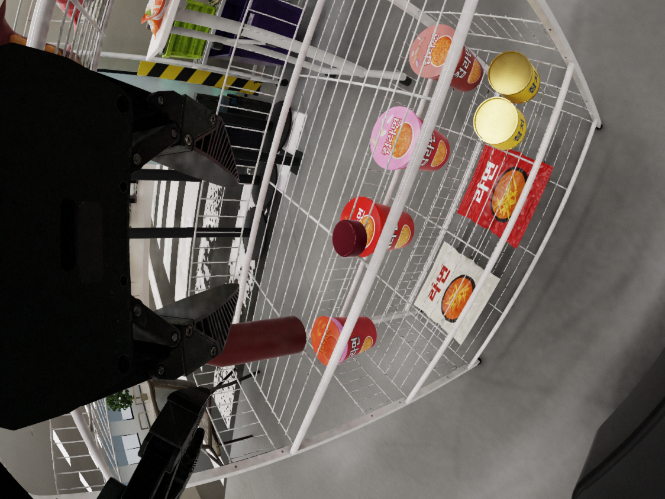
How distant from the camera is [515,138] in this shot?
1.318 feet

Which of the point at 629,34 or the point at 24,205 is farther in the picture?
the point at 629,34

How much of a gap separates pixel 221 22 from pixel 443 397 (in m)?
1.257

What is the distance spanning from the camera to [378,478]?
109.1 cm

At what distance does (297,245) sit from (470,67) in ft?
3.846

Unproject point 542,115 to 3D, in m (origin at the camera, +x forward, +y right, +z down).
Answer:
(0.641, 0.515, -0.333)

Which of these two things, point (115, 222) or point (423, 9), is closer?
point (115, 222)

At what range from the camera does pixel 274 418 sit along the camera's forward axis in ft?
5.805

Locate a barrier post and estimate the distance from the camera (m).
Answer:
(174, 231), 1.532 m

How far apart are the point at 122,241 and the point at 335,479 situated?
1668 mm

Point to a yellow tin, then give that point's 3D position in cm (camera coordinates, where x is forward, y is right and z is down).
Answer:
[506,131], at (40.0, 24.8, -17.0)

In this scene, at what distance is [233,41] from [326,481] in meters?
1.970

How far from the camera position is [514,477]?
666 millimetres

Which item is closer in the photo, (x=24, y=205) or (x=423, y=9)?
(x=24, y=205)

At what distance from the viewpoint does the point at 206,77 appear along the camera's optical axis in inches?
63.82

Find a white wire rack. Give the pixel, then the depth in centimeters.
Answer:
(381, 246), 28.3 centimeters

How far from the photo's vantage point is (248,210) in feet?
6.332

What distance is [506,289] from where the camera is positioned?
745mm

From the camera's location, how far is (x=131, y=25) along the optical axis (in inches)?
48.21

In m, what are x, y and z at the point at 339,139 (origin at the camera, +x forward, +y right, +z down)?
(1.251, 0.028, -0.436)
